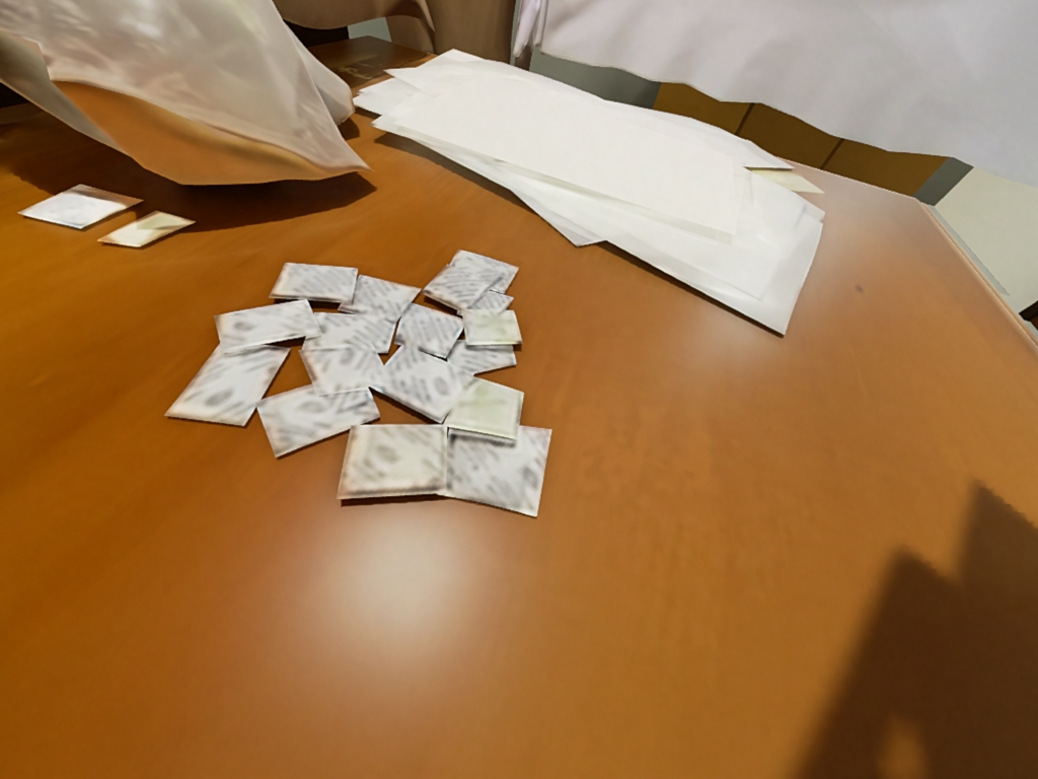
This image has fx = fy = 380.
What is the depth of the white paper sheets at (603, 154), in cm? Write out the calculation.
True size ≈ 28.8 cm
Endpoints: (433, 98), (734, 197)
Size in the image = √((734 - 433)² + (197 - 98)²) = 317 px
Distance = focal length × true size / size in the image = 380 × 28.8 / 317 = 34.5 cm
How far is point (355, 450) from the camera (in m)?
0.142
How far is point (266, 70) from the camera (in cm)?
21.7
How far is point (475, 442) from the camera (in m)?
0.154
